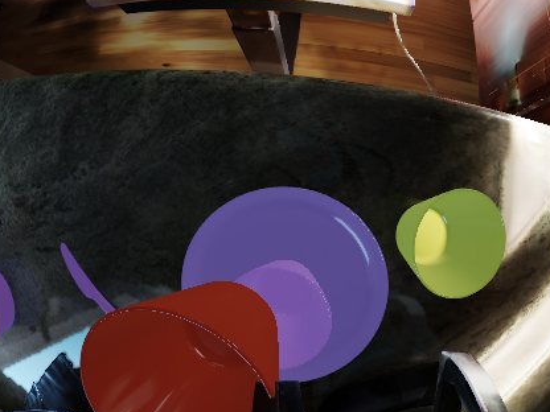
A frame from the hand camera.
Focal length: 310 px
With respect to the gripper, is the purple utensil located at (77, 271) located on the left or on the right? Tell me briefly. Left, no doubt.
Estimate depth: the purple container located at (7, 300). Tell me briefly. Maybe 31.6 cm.
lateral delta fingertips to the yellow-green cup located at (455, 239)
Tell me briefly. Close to 16.7 cm right.
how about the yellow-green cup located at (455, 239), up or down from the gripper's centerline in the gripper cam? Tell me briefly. The gripper should go up.
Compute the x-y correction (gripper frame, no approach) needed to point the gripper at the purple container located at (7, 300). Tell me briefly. Move 37.3 cm left and 7.3 cm down.
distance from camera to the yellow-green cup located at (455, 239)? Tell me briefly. About 24.5 cm.
